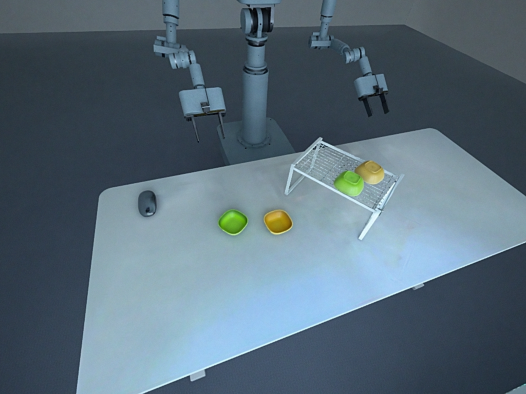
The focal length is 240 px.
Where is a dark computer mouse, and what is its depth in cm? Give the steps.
Pixel: (143, 204)
Edge pixels: (147, 190), (147, 217)
Size in pixels = 217 - 190 = 27 px
Physical size ≈ 10.5 cm
Distance = focal length · physical size / size in pixels = 240 · 10.5 / 27 = 93.3 cm
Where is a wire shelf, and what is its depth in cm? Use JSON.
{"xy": [386, 199], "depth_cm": 75.1}
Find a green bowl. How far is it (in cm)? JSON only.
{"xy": [234, 221], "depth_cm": 86.8}
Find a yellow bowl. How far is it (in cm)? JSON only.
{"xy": [277, 227], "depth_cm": 86.4}
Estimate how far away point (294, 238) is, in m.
0.845
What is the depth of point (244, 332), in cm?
64.8
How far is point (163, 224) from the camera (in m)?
0.850
